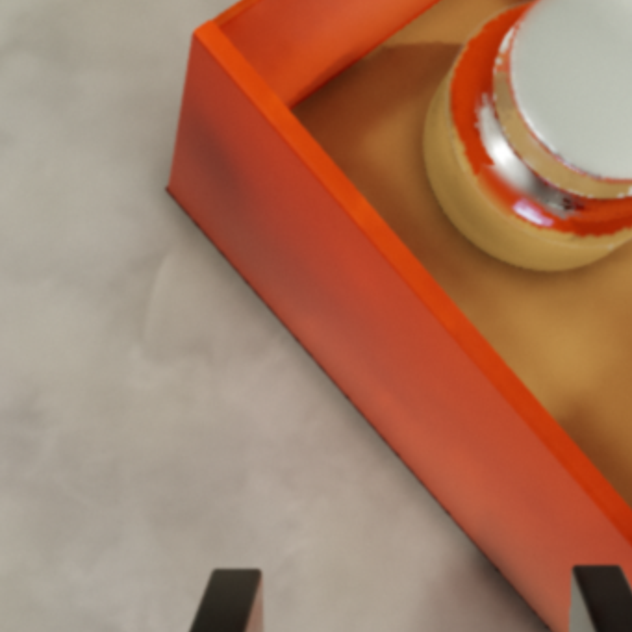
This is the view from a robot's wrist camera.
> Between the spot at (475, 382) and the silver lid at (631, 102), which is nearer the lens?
the spot at (475, 382)
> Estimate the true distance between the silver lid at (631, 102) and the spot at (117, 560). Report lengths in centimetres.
19.8 cm
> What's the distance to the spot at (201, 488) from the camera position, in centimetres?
31.1 cm
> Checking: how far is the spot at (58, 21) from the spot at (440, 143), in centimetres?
12.7 cm
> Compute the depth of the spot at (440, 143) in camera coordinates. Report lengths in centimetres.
32.6 cm
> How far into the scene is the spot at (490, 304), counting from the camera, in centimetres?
33.9 cm
